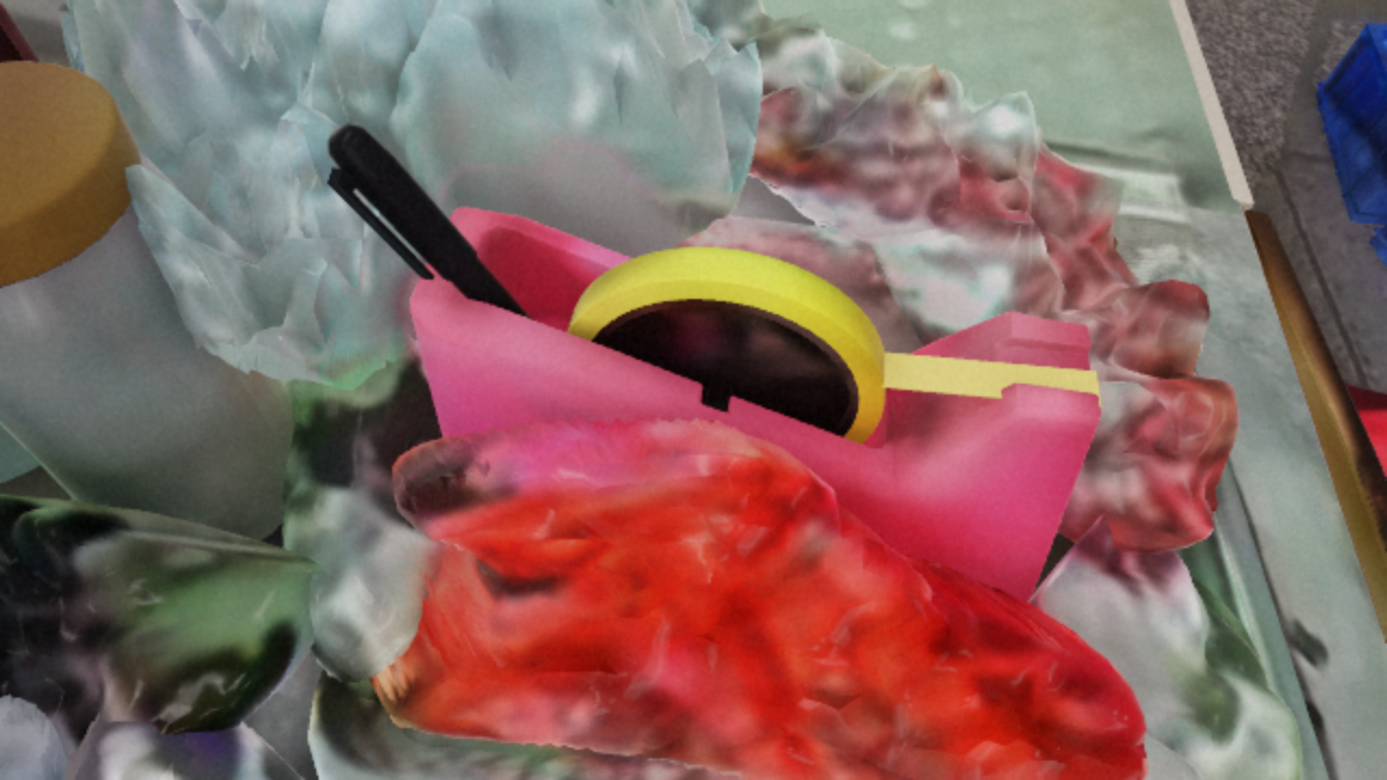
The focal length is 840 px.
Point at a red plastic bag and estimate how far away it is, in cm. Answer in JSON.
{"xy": [664, 625], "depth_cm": 20.6}
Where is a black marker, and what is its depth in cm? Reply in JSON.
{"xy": [345, 146], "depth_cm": 18.1}
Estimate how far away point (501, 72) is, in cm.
22.7
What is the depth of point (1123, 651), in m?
0.26
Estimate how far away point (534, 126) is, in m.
0.24
